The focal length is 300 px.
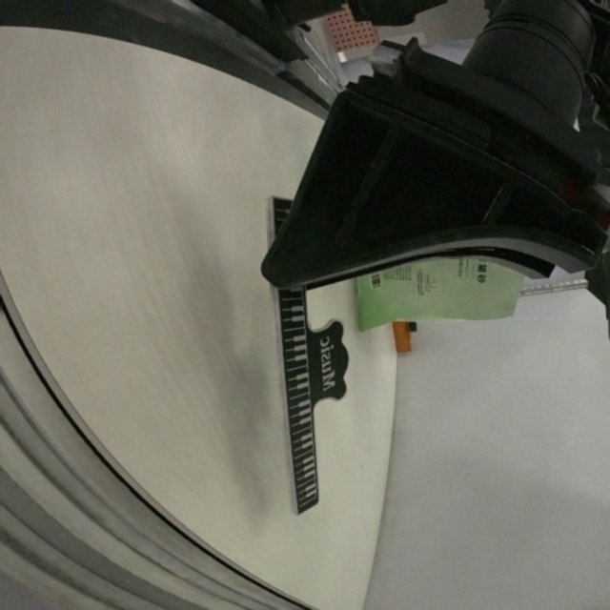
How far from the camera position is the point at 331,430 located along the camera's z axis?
258 mm

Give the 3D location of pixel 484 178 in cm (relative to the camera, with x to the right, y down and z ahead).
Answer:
(5.7, -4.0, 7.7)

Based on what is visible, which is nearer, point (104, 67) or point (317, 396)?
point (104, 67)

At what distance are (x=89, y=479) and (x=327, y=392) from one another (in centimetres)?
11.1

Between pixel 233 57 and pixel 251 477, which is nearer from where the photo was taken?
pixel 251 477

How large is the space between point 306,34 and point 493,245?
1.868 feet

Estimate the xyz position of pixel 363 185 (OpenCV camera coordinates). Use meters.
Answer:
(0.019, -0.039, 0.092)

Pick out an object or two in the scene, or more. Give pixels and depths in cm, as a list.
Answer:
- clip (307,352): 13.2 cm

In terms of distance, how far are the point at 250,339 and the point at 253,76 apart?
9.30 inches

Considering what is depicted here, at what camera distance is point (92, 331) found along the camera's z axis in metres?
0.073

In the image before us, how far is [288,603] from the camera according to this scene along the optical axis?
0.516 feet

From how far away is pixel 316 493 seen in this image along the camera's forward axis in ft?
0.439

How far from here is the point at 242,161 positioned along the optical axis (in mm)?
167

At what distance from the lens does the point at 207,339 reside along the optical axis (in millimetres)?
123

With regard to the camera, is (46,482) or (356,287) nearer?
(46,482)

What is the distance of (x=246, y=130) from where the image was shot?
174mm

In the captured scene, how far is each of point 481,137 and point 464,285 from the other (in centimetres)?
31.8

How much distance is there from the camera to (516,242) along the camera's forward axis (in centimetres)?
7.4
